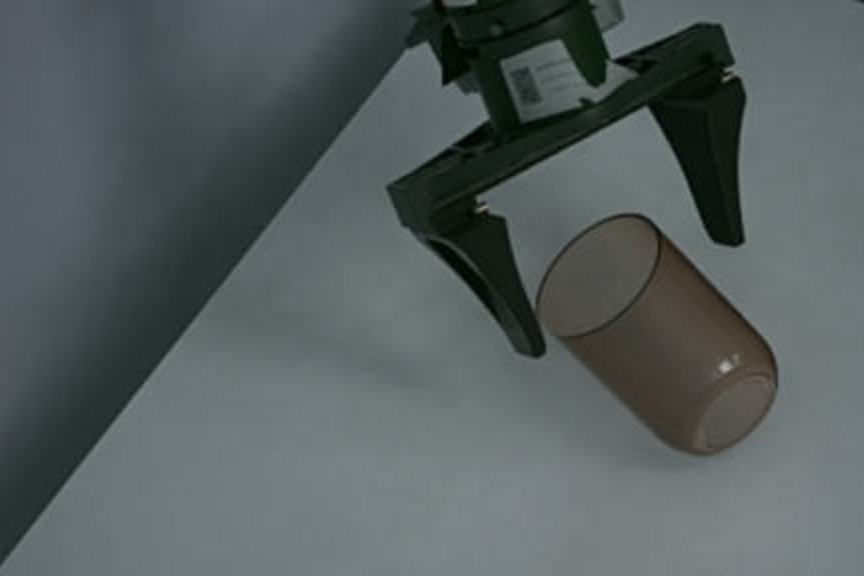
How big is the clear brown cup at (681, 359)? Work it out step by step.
Physical size ≈ 11.5 cm
Edges: (566, 244), (753, 431)
Size in the image = sqrt((753 - 566)^2 + (431 - 244)^2) = 264 px
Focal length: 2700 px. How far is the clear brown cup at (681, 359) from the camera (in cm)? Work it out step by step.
Distance from the camera = focal length * physical size / size in the image = 2700 * 11.5 / 264 = 117.6 cm
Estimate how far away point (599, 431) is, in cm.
119.0
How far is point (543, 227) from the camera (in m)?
1.27
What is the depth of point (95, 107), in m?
1.28
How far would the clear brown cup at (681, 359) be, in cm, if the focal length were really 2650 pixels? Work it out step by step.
Distance from the camera = focal length * physical size / size in the image = 2650 * 11.5 / 264 = 115.4 cm
